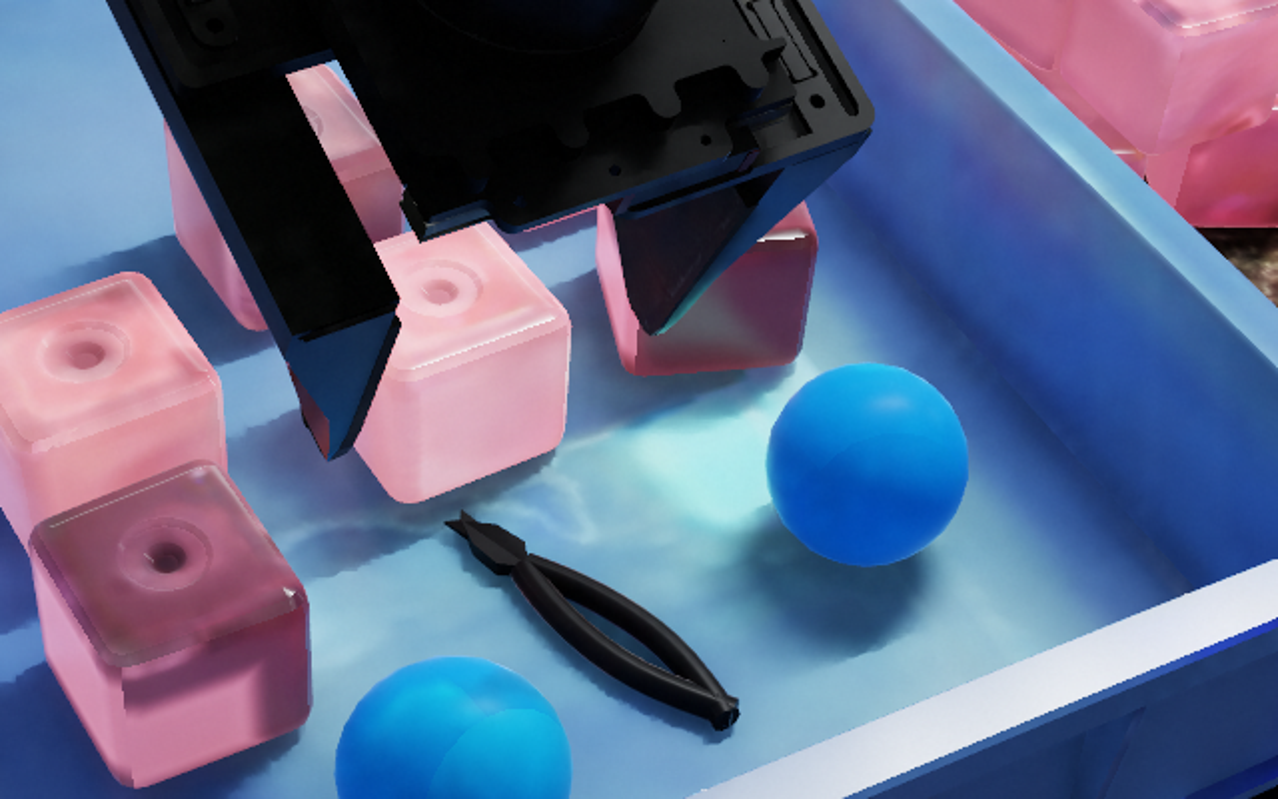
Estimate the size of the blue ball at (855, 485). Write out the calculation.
Real size ~ 5.6 cm
Endpoints: (821, 555), (911, 373)
Apparent size = sqrt((911 - 821)**2 + (555 - 373)**2) = 203 px
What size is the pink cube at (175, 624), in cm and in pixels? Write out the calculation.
Real size ~ 7.3 cm
Endpoints: (120, 487), (227, 754)
Apparent size = sqrt((227 - 120)**2 + (754 - 487)**2) = 288 px
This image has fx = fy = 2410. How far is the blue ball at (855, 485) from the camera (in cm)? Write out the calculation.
Distance = focal length * real size / apparent size = 2410 * 5.6 / 203 = 66.5 cm
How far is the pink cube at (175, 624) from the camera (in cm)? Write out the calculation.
Distance = focal length * real size / apparent size = 2410 * 7.3 / 288 = 61.1 cm
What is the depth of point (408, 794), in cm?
55.9
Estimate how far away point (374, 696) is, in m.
0.58
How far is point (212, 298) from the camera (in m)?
0.75
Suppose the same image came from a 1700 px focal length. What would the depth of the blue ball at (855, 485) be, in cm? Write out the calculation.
Distance = focal length * real size / apparent size = 1700 * 5.6 / 203 = 46.9 cm
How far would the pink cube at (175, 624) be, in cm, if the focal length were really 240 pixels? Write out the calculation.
Distance = focal length * real size / apparent size = 240 * 7.3 / 288 = 6.1 cm
